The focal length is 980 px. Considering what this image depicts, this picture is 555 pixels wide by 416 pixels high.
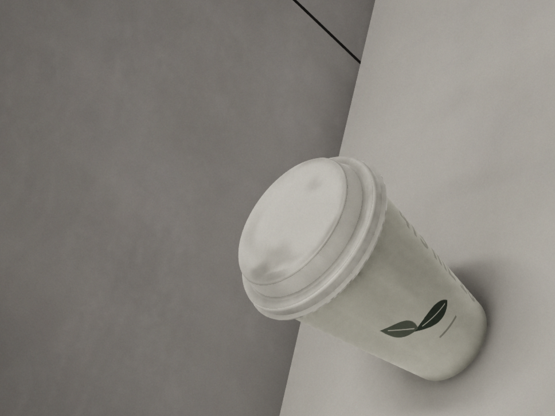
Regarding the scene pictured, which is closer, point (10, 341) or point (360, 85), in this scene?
point (10, 341)

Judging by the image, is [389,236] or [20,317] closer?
[389,236]

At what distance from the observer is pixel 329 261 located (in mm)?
452

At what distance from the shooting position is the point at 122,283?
55.5 cm

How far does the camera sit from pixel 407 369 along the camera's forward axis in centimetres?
52.6

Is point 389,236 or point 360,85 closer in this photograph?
point 389,236

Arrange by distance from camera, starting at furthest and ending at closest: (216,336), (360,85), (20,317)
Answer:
1. (360,85)
2. (216,336)
3. (20,317)

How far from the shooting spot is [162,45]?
625 millimetres

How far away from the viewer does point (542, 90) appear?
60.2 cm

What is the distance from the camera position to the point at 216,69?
65.5cm

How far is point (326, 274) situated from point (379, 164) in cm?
24.1

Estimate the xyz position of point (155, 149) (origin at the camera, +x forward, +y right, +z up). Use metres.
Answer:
(0.598, -0.074, 0.036)

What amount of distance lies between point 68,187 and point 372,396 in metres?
0.210

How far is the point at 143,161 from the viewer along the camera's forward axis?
1.931 ft

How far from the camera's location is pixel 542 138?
579mm

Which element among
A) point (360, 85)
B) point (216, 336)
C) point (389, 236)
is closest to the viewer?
point (389, 236)

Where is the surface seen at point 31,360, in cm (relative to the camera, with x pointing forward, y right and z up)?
(50.1, -12.6, -7.8)

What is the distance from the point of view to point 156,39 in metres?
0.623

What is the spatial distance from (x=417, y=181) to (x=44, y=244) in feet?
0.816

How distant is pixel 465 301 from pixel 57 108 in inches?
9.85

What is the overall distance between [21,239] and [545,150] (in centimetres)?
30.1

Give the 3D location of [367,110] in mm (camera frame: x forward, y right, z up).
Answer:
(730, 67, 73)

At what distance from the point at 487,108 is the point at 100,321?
0.281 metres
